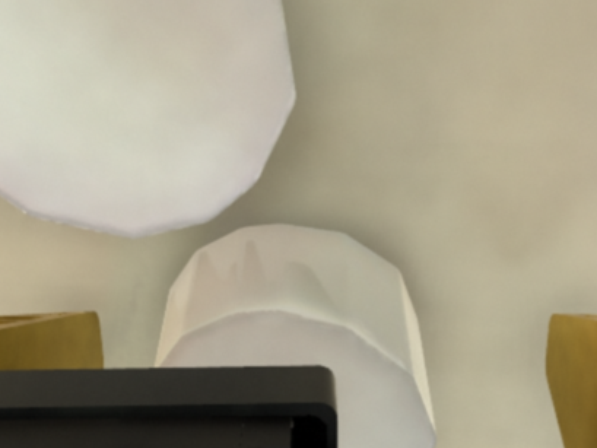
How far does the camera sit from pixel 27,102 (millimetres)?
Answer: 131
What's the distance to pixel 387,410 from the camera position (millimetres)?
Answer: 158
Report the depth value at pixel 70,431. Report lengths in millimetres.
Answer: 84
Along the viewing direction, how far away is pixel 222,184 (millimetres)?
Answer: 137
From the camera, how far is pixel 244,162 (millimetres)?
Answer: 136
